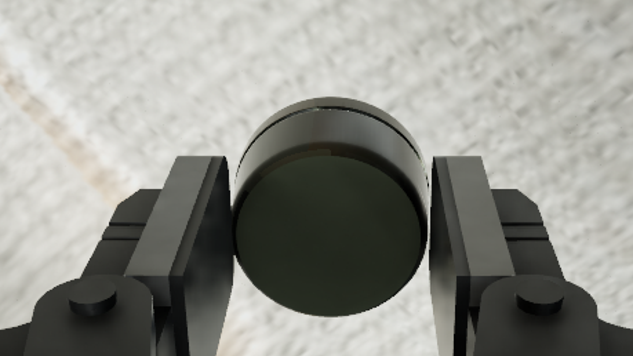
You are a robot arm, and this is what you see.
From the lens, point (414, 51) is about 12.6 inches away.
The range from the camera to point (589, 257) is 13.8 inches.
Measured from the camera, point (524, 33) is 12.4 inches away.
The camera is separated from point (495, 169) by 13.3 inches.
